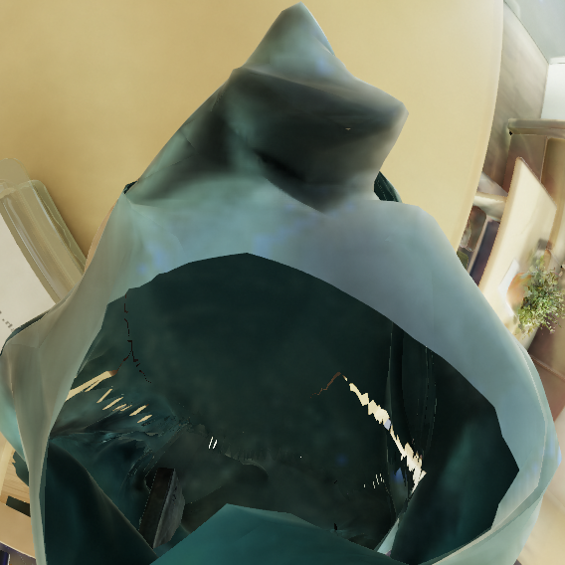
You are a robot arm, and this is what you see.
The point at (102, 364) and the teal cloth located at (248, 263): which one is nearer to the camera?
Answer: the point at (102, 364)
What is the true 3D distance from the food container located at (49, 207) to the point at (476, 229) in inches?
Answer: 55.3 in
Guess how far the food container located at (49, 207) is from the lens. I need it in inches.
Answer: 5.9 in
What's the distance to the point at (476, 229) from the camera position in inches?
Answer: 43.3 in
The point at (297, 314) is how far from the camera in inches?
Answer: 5.9 in
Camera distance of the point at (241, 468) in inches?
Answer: 3.9 in
